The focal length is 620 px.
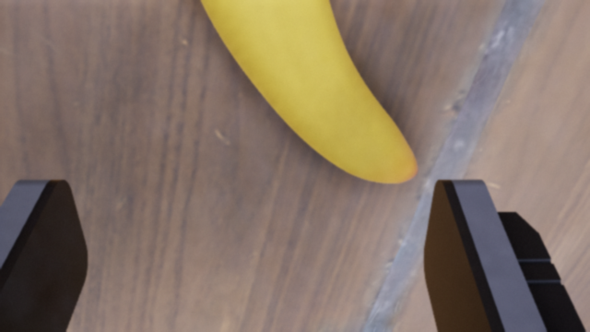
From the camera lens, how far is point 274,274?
0.296m

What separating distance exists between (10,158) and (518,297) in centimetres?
20.2

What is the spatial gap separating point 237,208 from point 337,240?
54 mm

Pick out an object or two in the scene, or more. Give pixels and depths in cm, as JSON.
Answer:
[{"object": "yellow banana", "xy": [334, 120], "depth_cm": 20.7}]

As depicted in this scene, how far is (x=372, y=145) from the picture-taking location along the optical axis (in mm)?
222

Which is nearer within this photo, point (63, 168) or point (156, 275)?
point (63, 168)

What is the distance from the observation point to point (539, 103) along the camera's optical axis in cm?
27.1

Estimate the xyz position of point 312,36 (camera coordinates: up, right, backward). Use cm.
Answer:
(3.8, 0.5, -18.3)

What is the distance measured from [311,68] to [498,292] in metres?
0.122

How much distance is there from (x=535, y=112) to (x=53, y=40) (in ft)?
0.651

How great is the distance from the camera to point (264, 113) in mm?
243

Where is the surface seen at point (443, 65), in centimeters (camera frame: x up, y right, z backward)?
(4.0, 5.9, -24.8)

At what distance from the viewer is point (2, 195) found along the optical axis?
0.238 metres

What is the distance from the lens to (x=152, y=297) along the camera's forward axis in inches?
11.31

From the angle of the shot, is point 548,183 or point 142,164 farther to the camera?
point 548,183

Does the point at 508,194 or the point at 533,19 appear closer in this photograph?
the point at 533,19

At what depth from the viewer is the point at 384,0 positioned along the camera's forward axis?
226mm

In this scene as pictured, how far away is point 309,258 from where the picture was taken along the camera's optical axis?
29.5 centimetres
